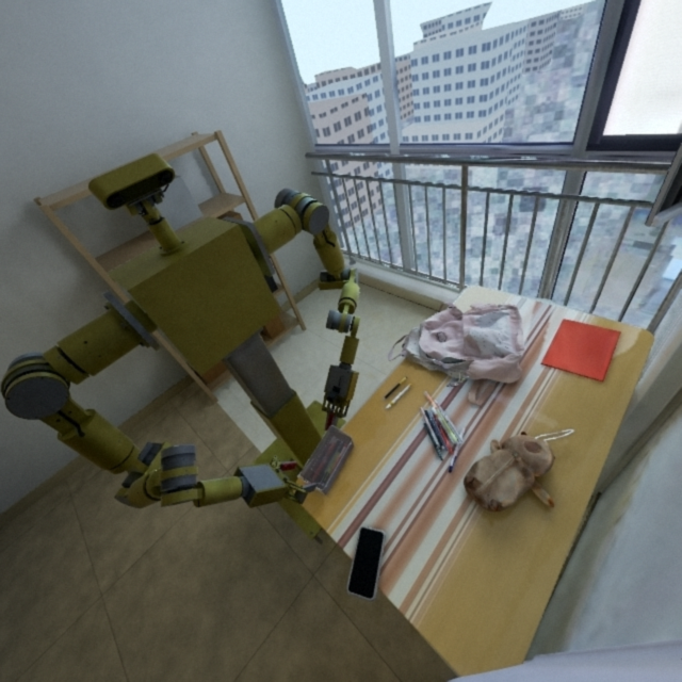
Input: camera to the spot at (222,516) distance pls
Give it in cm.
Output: 177.1
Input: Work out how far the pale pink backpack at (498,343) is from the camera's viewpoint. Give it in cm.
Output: 109.6
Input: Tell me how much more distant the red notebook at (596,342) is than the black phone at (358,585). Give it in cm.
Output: 32.3
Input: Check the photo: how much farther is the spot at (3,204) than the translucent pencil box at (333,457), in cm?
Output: 56.4
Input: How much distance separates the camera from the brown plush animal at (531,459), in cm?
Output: 83.2
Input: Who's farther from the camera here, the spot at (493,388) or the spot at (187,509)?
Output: spot at (187,509)
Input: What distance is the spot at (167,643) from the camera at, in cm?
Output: 142.6
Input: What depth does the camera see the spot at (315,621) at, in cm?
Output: 135.5
